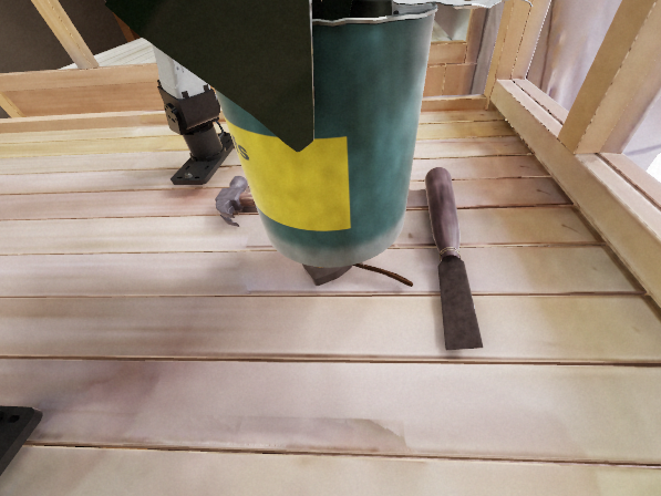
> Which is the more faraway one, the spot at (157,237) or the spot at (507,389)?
The spot at (157,237)
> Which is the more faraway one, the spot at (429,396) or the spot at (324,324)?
The spot at (324,324)
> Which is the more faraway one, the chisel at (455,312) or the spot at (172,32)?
The chisel at (455,312)
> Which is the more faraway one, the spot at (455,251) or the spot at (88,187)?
The spot at (88,187)
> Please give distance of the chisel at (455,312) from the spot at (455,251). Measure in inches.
Approx. 3.2 inches
